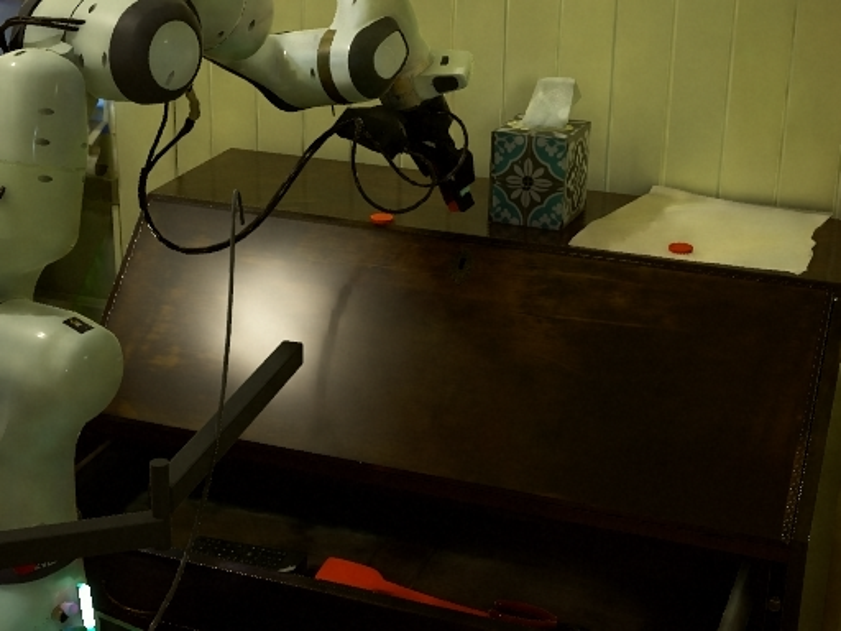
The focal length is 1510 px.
> Does the patterned tissue box measure less than 0.3 m from side to side?
Yes.
> Distance of the patterned tissue box from the lens?
Maybe 2.08 m.
> What does the patterned tissue box measure lengthwise?
About 0.20 m, I think.
> Can you measure the patterned tissue box near <524, 194> to the paper sheet near <736, 234>?
It's about 0.30 m.
